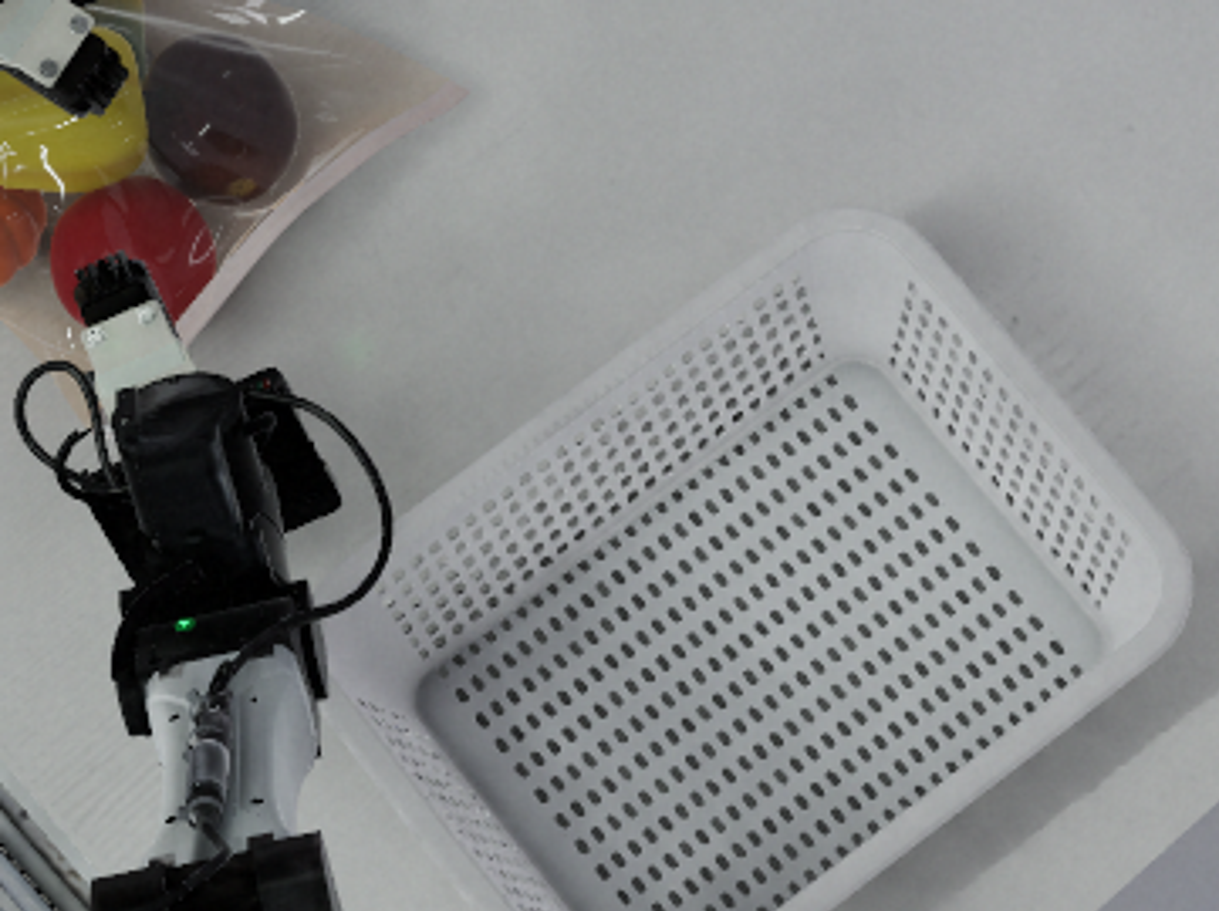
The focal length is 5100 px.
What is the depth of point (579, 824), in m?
2.374
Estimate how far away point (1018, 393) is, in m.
2.328
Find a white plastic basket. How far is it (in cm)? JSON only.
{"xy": [883, 247], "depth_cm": 235.7}
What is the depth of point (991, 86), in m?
2.487
